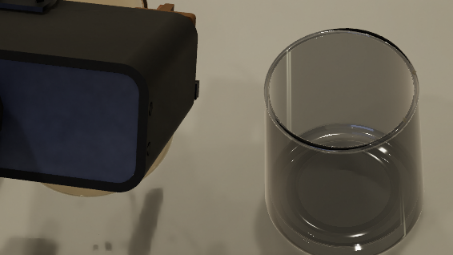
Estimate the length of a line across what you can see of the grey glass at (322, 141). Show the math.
Physical size ≈ 7.2 cm
Edges: (265, 142), (421, 141)
Size in the image = √((421 - 265)² + (142 - 141)²) = 156 px
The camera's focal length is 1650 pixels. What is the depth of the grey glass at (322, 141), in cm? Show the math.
Depth = focal length · physical size / size in the image = 1650 · 7.2 / 156 = 76.2 cm
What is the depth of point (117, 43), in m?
0.612
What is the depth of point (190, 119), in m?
0.851
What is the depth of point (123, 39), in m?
0.618
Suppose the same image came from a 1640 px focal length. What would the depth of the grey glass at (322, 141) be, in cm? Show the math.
Depth = focal length · physical size / size in the image = 1640 · 7.2 / 156 = 75.7 cm
